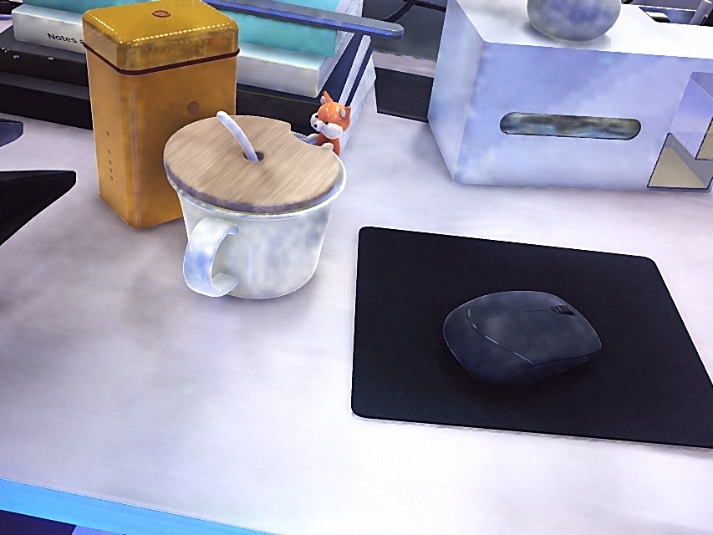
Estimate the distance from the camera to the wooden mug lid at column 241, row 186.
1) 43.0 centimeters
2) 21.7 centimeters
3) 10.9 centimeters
1)
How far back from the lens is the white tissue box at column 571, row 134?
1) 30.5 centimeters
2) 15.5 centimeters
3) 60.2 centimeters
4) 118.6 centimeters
3)
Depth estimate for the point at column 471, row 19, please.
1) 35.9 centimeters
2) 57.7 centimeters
2)
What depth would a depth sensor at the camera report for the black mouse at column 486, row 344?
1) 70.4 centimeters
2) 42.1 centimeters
2)
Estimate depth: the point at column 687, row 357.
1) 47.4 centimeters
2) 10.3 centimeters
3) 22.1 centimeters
1)
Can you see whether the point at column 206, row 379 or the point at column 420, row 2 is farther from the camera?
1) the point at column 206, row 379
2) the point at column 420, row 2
2)
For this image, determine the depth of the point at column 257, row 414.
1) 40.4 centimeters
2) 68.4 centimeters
1)
